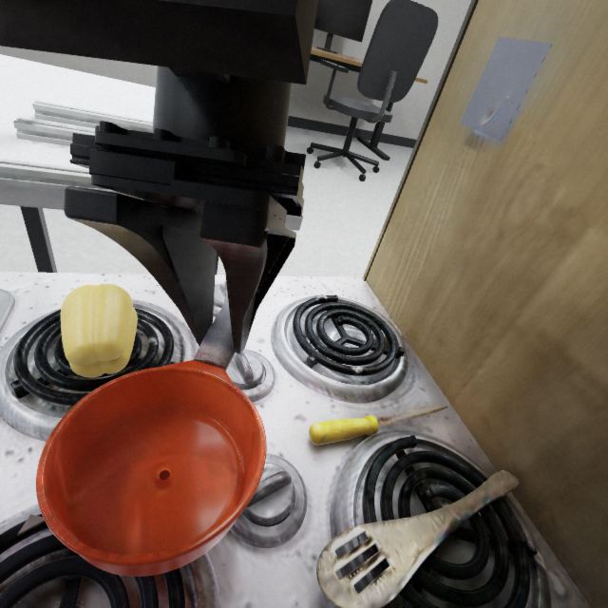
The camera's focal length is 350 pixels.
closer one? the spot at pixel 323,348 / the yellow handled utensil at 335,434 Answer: The yellow handled utensil at 335,434, by the look of it.
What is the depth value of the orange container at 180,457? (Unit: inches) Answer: Estimated at 6.9 inches.
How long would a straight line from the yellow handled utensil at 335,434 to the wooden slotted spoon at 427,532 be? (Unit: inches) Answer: Around 3.1 inches.
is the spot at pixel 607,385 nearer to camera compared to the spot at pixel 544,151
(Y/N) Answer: Y
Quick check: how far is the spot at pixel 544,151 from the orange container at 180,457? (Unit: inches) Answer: roughly 11.4 inches
